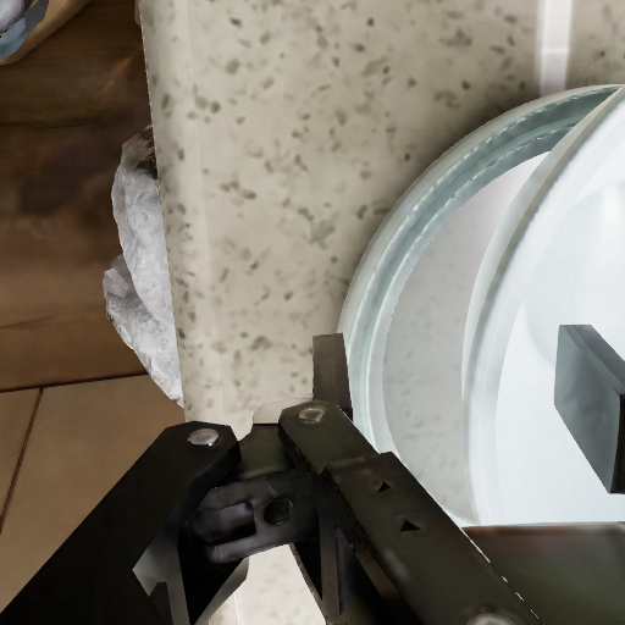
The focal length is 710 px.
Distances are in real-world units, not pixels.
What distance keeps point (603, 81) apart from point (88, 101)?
87.4cm

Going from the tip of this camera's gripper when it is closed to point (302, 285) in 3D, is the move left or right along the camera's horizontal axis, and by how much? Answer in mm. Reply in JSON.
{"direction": "left", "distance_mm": 35}

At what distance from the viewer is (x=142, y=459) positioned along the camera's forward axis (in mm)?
113

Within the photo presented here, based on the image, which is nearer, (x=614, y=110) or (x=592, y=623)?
(x=592, y=623)

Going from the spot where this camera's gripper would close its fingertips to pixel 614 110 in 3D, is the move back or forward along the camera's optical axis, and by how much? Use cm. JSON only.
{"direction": "back", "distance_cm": 3.0}

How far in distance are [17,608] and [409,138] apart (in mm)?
175

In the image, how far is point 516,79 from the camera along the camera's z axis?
0.222 m

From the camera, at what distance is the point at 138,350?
31.2 centimetres

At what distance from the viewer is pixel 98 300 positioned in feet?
3.493

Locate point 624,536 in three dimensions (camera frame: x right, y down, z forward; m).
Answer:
(0.041, 0.030, 0.095)

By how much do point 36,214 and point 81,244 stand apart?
0.074 metres

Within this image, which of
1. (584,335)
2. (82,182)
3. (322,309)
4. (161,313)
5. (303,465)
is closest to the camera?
(303,465)

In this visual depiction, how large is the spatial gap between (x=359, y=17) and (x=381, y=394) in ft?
0.393

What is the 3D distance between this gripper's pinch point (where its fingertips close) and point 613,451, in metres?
0.046

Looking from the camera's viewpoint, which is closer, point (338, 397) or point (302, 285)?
point (338, 397)

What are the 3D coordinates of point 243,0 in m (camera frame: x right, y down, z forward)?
(-0.019, -0.086, 0.197)

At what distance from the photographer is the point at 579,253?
0.236 metres

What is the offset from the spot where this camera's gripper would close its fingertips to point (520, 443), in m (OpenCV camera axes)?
(0.036, 0.031, 0.061)

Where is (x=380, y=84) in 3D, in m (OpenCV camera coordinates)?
(0.020, -0.068, 0.213)

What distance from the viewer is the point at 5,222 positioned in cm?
100.0

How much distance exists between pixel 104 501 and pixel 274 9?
0.150 metres

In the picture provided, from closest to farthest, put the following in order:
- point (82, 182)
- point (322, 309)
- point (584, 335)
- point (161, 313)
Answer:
point (584, 335) → point (322, 309) → point (161, 313) → point (82, 182)

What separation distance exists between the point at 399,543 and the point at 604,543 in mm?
29

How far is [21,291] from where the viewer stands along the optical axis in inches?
40.75

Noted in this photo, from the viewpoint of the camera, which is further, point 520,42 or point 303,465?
point 520,42

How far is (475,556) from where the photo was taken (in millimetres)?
82

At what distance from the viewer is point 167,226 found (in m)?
0.219
